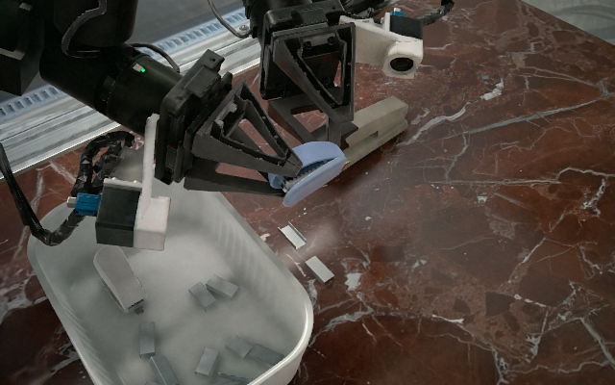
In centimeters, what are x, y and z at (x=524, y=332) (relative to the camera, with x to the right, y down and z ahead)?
(18.7, 12.0, 50.7)

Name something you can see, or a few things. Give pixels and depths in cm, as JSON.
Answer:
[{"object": "blue small stapler", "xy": [322, 158], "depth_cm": 45.5}, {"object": "grey staples", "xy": [170, 377], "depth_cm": 46.8}, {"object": "white small stapler", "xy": [106, 261], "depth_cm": 51.0}]

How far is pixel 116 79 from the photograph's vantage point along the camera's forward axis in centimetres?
42.7

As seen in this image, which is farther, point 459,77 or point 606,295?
point 459,77

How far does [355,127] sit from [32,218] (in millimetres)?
325

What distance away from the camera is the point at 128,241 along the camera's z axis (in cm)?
39.7

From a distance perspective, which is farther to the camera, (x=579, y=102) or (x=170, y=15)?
(x=170, y=15)

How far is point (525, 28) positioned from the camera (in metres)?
0.840

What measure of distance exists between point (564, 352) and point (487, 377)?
7.3 centimetres

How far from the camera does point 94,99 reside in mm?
439

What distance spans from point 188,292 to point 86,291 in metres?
0.093

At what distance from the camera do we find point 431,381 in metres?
0.477

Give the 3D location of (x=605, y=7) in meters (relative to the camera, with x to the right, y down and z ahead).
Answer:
(0.439, -0.272, 0.867)

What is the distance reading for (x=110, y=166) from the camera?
407 mm

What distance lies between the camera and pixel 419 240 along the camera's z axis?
22.72 inches

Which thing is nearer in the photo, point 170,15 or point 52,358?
point 52,358

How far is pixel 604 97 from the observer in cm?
73.0

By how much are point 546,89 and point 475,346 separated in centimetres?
39.1
